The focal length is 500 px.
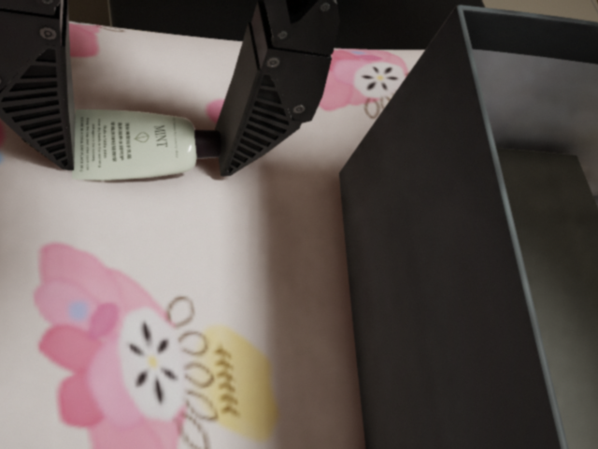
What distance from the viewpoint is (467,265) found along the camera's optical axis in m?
0.144

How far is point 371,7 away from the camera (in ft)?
2.399

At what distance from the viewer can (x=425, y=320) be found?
0.537 ft

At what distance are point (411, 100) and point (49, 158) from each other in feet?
0.462

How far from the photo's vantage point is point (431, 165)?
168 mm

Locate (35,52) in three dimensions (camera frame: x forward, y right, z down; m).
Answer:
(0.153, -0.081, -0.052)

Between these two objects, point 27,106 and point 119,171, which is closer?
point 27,106

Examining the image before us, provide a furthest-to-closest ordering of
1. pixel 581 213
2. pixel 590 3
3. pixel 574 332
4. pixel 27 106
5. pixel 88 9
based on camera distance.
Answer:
pixel 590 3 > pixel 88 9 > pixel 581 213 > pixel 574 332 > pixel 27 106

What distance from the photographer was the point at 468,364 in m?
0.140

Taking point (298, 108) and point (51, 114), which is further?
point (298, 108)

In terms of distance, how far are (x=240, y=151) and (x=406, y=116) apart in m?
0.072

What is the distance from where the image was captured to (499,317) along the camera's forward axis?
0.130 metres

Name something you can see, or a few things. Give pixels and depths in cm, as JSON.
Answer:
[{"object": "small pale green tube", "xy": [135, 145], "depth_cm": 21.2}]

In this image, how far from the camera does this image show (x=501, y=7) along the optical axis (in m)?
1.345

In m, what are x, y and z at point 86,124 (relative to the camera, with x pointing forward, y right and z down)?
(0.215, -0.091, -0.043)

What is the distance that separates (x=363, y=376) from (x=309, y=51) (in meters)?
0.129

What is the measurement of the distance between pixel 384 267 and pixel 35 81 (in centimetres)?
13.9

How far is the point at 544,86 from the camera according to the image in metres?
0.200
